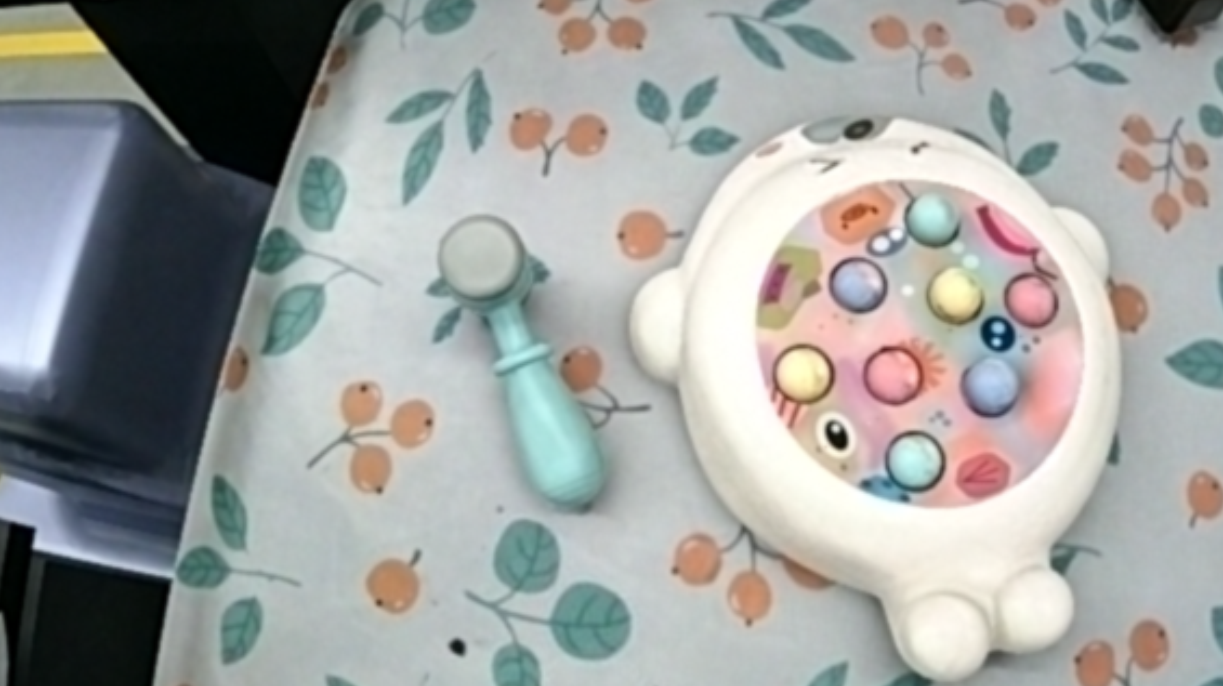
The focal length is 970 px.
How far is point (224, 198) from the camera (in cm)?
62.1
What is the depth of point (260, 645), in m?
0.40
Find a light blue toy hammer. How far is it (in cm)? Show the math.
Location: (544, 427)
Opposite edges: (464, 218), (588, 499)
Apparent span = √((588 - 464)² + (499 - 218)²) = 307 px
True span ≈ 12.8 cm
Depth = focal length · true span / apparent span = 970 · 12.8 / 307 = 40.4 cm
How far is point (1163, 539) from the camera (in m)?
0.42
